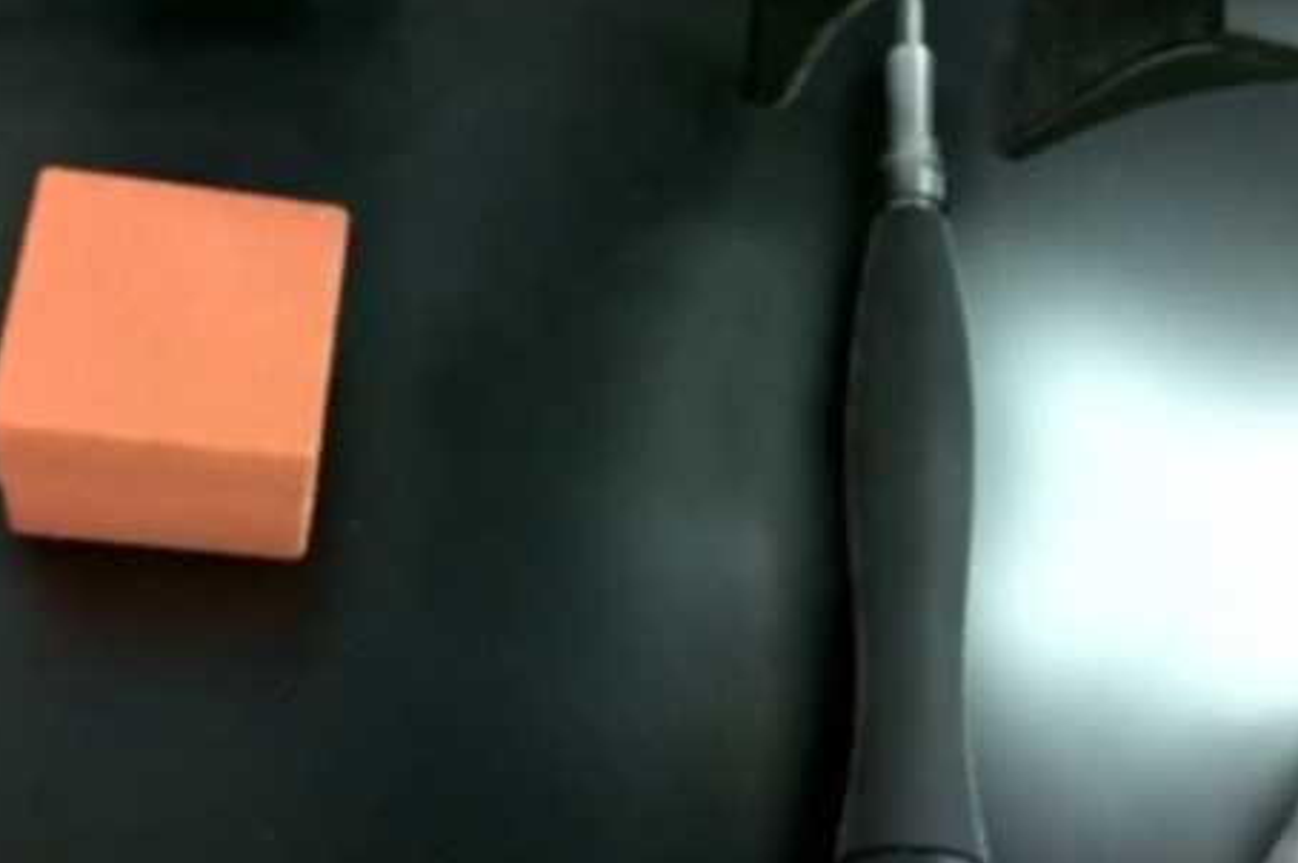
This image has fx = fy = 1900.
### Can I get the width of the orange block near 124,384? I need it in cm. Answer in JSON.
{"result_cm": 3.5}

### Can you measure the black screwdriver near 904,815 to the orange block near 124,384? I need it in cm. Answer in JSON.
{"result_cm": 10.1}

